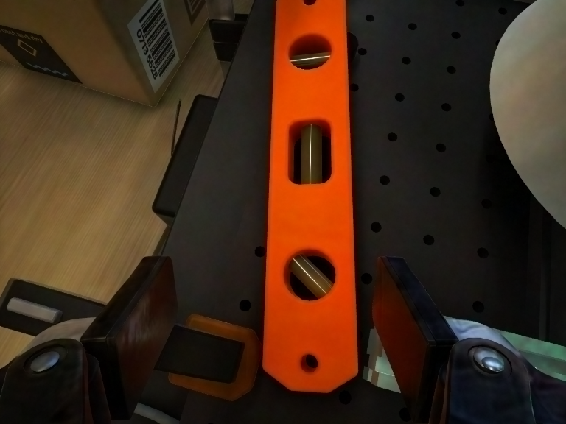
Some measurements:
estimated 3D distance, the surface at (344, 369) to the spirit level at pixel (312, 74):
0.130 meters
3D dist the surface at (306, 81) to the surface at (316, 140):
0.030 meters
the surface at (493, 295)–the surface at (217, 277) distance:
0.129 meters
the surface at (217, 277) camera distance:
0.179 meters
nearer of the spirit level at pixel (312, 74) and the surface at (344, 369):
the surface at (344, 369)
camera depth of the surface at (316, 140):
0.167 meters
camera depth of the surface at (493, 295):
0.163 meters
